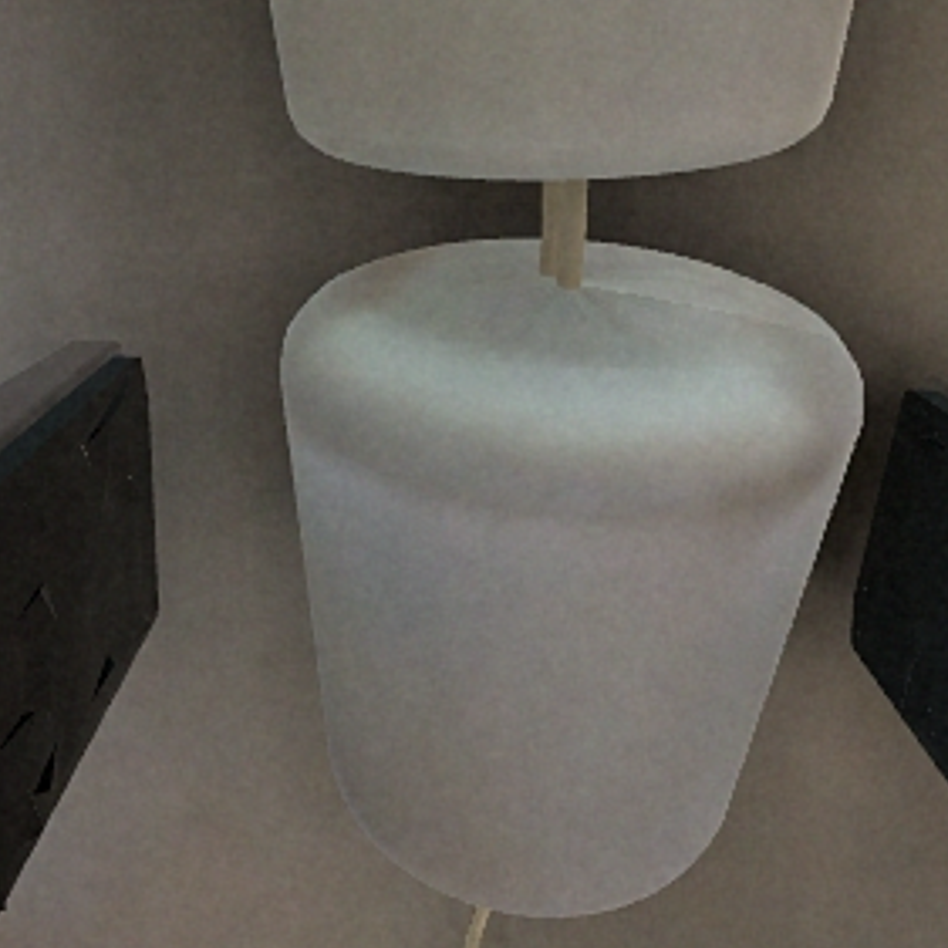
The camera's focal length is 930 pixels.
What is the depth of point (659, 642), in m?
0.05
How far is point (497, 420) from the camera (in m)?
0.05
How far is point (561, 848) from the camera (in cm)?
6.1
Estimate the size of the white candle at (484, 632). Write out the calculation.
True span ≈ 4.7 cm
Edges: (402, 869), (620, 246)
Span in pixels = √((620 − 402)² + (869 − 246)²) = 660 px
